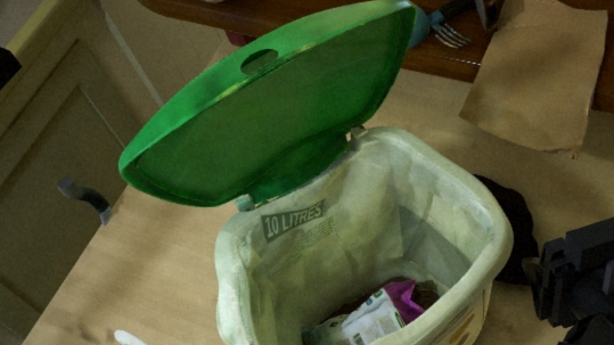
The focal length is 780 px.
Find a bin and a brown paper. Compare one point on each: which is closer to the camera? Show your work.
Bin: at (284, 103), depth ≈ 71.0 cm
Brown paper: at (522, 98), depth ≈ 87.1 cm
Compare the depths: 71.0 < 87.1
Answer: bin
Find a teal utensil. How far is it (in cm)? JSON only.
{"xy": [438, 16], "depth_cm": 93.4}
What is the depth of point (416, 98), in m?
1.089
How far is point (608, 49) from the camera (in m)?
0.870
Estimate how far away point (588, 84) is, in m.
0.851
